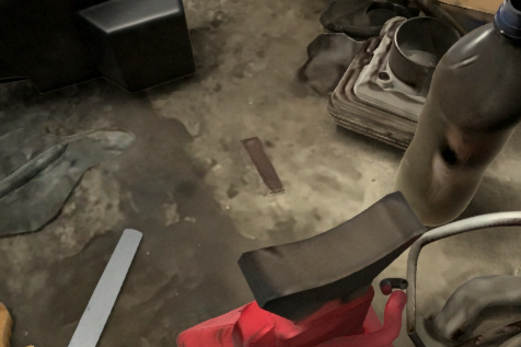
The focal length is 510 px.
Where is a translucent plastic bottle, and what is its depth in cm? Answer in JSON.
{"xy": [448, 146], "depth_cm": 44.5}
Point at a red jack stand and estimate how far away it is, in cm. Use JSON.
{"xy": [310, 281], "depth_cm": 24.1}
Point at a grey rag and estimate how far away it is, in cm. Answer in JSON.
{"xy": [31, 161], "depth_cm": 58.6}
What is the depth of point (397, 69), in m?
0.560
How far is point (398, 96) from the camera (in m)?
0.576
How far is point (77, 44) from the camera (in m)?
0.598
